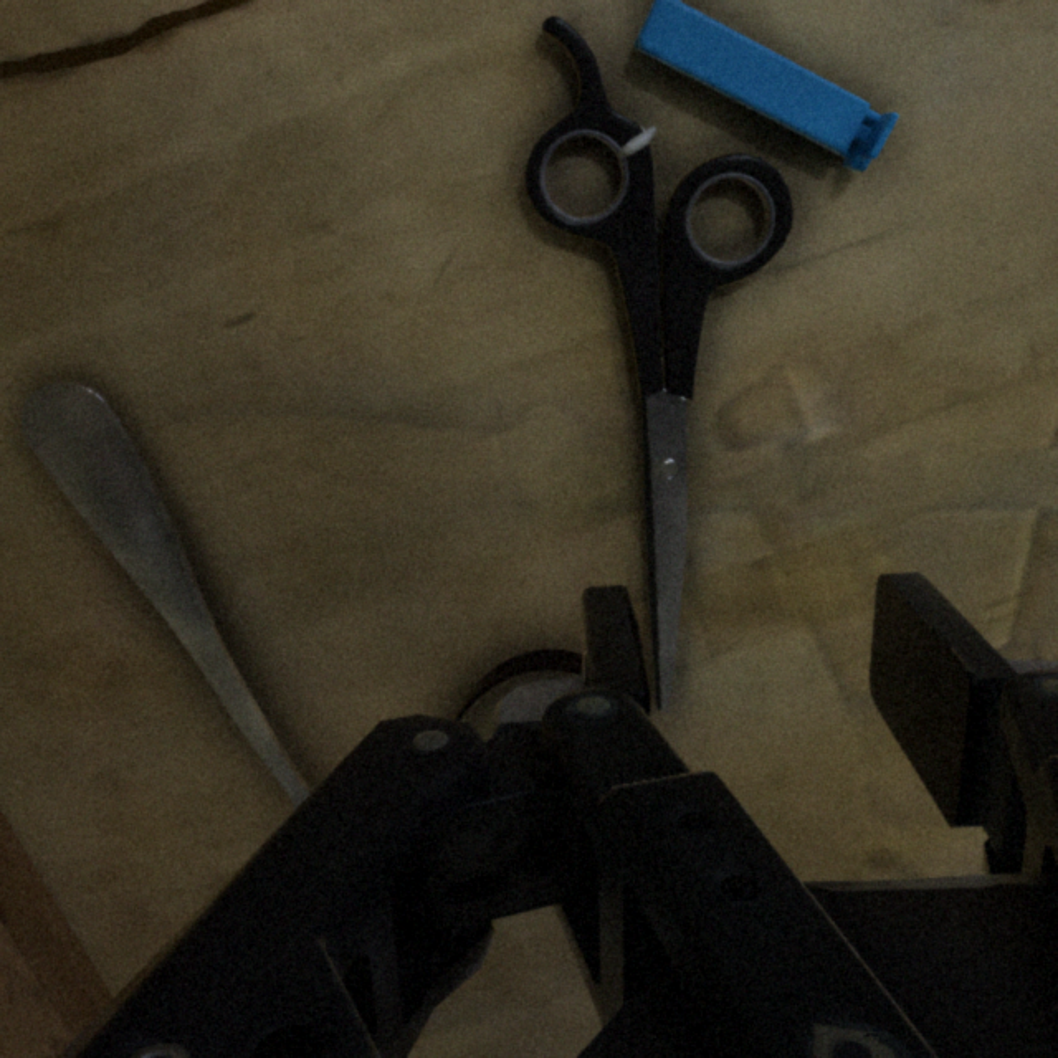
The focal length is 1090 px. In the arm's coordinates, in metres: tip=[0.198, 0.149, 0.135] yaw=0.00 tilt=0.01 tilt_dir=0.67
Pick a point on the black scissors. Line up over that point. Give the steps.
Black scissors: pixel (660, 476)
Where the gripper would land: (664, 462)
Offset right in the picture ≈ -0.001 m
Offset up in the picture ≈ -0.004 m
Picture right, in the arm's axes = (cos(yaw), sin(yaw)) = (cos(0.00), sin(0.00)) = (1.000, 0.000)
Picture up, in the arm's axes = (-sin(yaw), cos(yaw)) = (0.000, 1.000)
Move = offset right × picture right + offset up × picture up = -0.001 × (1.000, 0.000) + (-0.004) × (0.000, 1.000) = (-0.001, -0.004) m
Goal = tip + move = (0.198, 0.149) + (-0.001, -0.004) = (0.197, 0.145) m
Distance to move = √((-0.001)² + (-0.004)²) = 0.004 m
Lined up before the move (within 0.02 m)? 0.004 < 0.02, so yes
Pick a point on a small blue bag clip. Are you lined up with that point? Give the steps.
Small blue bag clip: pixel (830, 113)
Where the gripper would land: (664, 462)
Offset right in the picture ≈ 0.036 m
Offset up in the picture ≈ 0.078 m
Picture right, in the arm's axes = (cos(yaw), sin(yaw)) = (cos(0.00), sin(0.00)) = (1.000, 0.000)
Picture up, in the arm's axes = (-sin(yaw), cos(yaw)) = (0.000, 1.000)
Move = offset right × picture right + offset up × picture up = 0.036 × (1.000, 0.000) + 0.078 × (0.000, 1.000) = (0.036, 0.078) m
Goal = tip + move = (0.198, 0.149) + (0.036, 0.078) = (0.234, 0.227) m
Distance to move = √(0.036² + 0.078²) = 0.086 m
Lined up (within 0.02 m)? 0.086 ≥ 0.02, so no
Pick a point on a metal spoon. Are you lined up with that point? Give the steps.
Metal spoon: pixel (88, 420)
Where the gripper would land: (664, 462)
Offset right in the picture ≈ -0.142 m
Offset up in the picture ≈ 0.015 m
Picture right, in the arm's axes = (cos(yaw), sin(yaw)) = (cos(0.00), sin(0.00)) = (1.000, 0.000)
Picture up, in the arm's axes = (-sin(yaw), cos(yaw)) = (0.000, 1.000)
Move = offset right × picture right + offset up × picture up = -0.142 × (1.000, 0.000) + 0.015 × (0.000, 1.000) = (-0.142, 0.015) m
Goal = tip + move = (0.198, 0.149) + (-0.142, 0.015) = (0.056, 0.164) m
Distance to move = √((-0.142)² + 0.015²) = 0.143 m
Lined up (within 0.02 m)? 0.143 ≥ 0.02, so no
